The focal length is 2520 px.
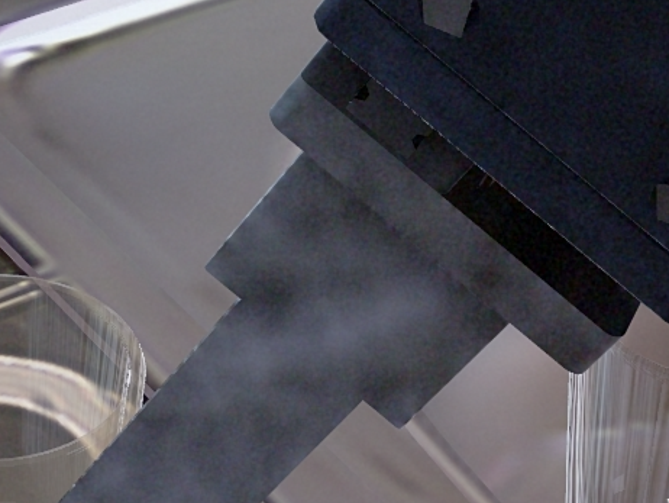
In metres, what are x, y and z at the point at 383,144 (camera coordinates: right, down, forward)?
(0.004, -0.010, 0.226)

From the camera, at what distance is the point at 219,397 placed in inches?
10.83

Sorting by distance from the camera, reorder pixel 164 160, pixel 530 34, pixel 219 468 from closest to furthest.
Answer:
1. pixel 530 34
2. pixel 219 468
3. pixel 164 160

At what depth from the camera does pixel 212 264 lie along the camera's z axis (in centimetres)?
26.5

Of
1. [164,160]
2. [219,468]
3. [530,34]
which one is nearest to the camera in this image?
[530,34]

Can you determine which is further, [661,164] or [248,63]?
[248,63]

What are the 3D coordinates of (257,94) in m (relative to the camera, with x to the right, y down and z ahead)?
(-0.020, -0.041, 0.660)

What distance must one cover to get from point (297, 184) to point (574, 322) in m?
0.04

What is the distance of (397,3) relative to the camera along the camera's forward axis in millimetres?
212

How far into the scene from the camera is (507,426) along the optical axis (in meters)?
0.67

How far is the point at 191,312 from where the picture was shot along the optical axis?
585 mm

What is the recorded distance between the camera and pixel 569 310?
22.7 centimetres

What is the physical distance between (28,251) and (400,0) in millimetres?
387

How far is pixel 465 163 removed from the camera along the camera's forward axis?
0.733ft

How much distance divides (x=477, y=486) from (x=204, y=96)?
0.16 m

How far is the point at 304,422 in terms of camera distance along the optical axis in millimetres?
272

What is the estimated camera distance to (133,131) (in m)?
0.64

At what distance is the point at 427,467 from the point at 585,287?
0.32 meters

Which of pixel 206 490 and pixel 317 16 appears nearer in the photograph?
pixel 317 16

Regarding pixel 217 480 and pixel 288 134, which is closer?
pixel 288 134

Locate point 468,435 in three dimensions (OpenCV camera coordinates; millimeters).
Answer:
(35, 48, 663)

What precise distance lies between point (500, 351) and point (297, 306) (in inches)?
16.99
